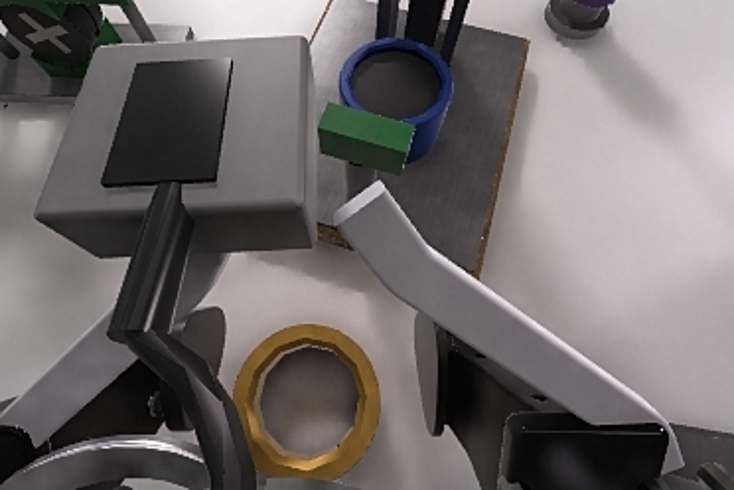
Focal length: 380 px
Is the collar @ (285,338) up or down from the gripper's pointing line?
down
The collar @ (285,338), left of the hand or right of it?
left
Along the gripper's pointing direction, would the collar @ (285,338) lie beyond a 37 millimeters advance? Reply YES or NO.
NO
